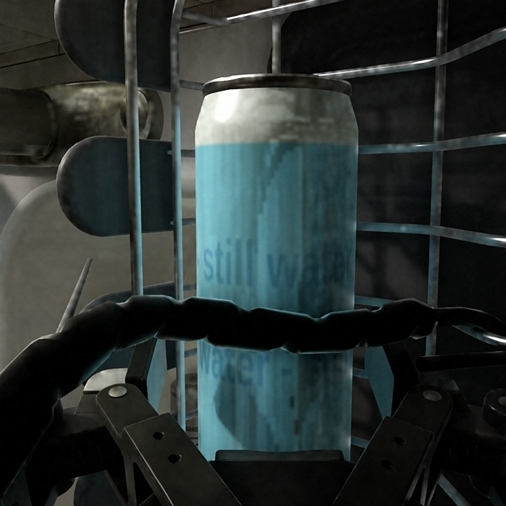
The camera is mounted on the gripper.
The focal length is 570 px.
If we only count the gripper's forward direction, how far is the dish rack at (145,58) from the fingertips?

~64 mm

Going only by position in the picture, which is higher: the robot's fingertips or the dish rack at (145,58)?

the dish rack at (145,58)

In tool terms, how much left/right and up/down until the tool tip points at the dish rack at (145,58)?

49 mm left and 89 mm up

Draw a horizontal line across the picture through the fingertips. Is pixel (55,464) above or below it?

below

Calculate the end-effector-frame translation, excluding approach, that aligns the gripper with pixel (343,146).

24 mm right and 64 mm up

